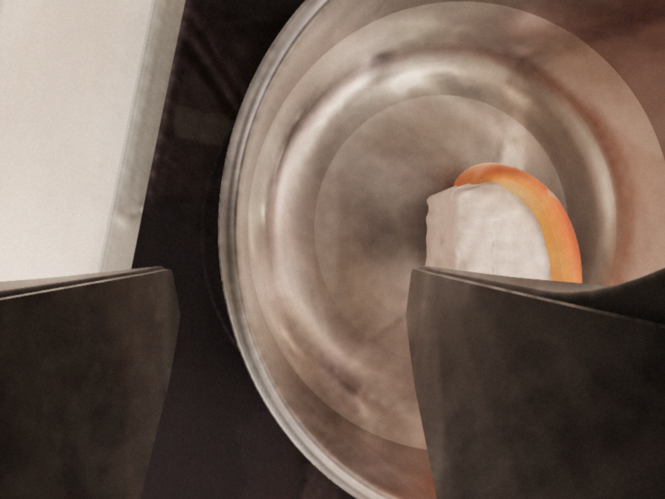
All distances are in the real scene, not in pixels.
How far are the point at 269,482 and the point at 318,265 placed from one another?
0.054 m

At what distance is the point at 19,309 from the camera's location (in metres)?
0.060

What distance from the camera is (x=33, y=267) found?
17.1cm

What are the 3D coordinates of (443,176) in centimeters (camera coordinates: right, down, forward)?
(2.8, -1.8, 18.5)

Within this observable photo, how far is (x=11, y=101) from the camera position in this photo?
0.557 ft

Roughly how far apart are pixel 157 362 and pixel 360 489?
0.049m

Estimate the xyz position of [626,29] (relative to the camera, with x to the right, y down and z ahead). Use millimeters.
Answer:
(65, -49, 165)

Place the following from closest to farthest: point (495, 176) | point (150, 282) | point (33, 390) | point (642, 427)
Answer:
point (642, 427) → point (33, 390) → point (150, 282) → point (495, 176)

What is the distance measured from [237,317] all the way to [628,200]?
4.48 inches

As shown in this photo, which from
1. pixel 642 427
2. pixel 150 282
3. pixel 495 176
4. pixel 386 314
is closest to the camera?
pixel 642 427

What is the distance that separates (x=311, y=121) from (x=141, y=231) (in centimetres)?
4.8

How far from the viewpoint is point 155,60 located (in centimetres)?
17.2

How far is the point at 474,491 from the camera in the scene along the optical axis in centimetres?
8.0

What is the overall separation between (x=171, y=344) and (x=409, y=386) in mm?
83

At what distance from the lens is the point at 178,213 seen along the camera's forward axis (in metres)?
0.174

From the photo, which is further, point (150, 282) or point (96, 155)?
point (96, 155)

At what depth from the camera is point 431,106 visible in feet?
0.607

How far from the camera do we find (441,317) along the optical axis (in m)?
0.093

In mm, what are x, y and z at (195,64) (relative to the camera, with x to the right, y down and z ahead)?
(-32, -44, 174)

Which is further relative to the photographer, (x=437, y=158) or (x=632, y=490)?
(x=437, y=158)

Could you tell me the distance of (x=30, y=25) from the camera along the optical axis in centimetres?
17.0

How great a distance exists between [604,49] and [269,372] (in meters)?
0.110

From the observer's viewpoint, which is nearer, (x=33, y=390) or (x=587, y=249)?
(x=33, y=390)
